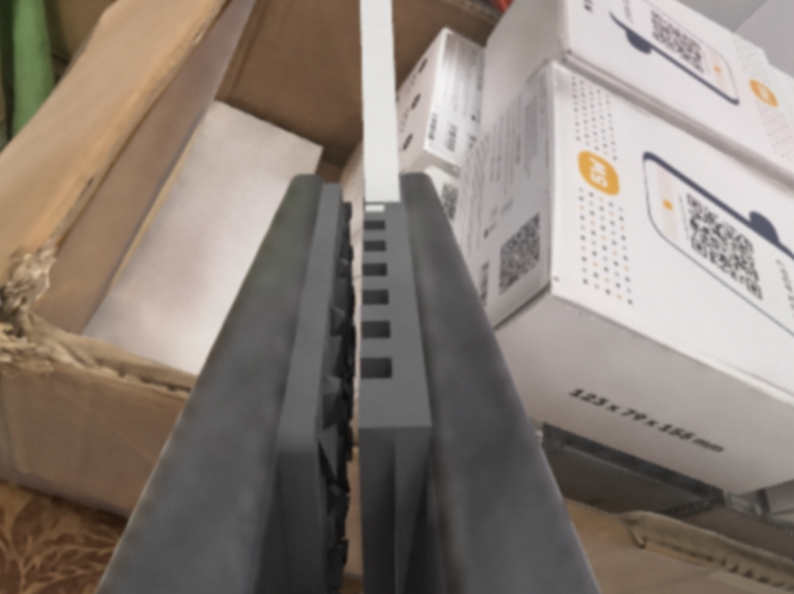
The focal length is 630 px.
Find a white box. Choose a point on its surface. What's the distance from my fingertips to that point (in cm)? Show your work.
Where the fingertips would meet: pixel (363, 269), depth ≈ 7.3 cm
White box: pixel (719, 358), depth ≈ 20.9 cm
Ahead = object depth - fingertip depth = 20.9 - 7.3 = 13.6 cm
Right of the fingertips ≈ 11.1 cm
Down from the fingertips ≈ 4.2 cm
Distance = sqrt(ahead^2 + right^2 + down^2) = sqrt(13.6^2 + 11.1^2 + 4.2^2) = 18.1 cm
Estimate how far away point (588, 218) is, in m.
0.219
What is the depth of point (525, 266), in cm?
21.2
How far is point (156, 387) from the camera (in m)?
0.190
